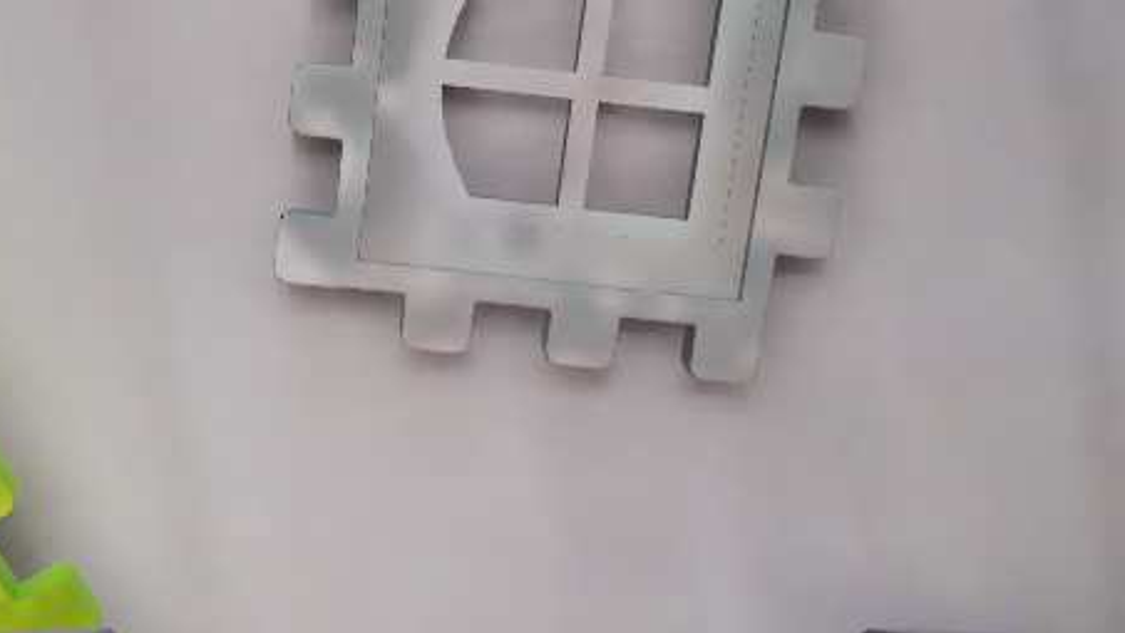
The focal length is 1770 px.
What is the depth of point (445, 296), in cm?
17.4
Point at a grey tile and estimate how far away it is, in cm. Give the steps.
Position in the image: (522, 246)
Edges: (342, 145), (839, 199)
Size in the image = √((839 − 342)² + (199 − 145)²) = 500 px
Real size ≈ 4.8 cm
Depth = focal length × real size / size in the image = 1770 × 4.8 / 500 = 17.0 cm
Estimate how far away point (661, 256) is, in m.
0.174
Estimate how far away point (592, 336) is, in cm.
17.4
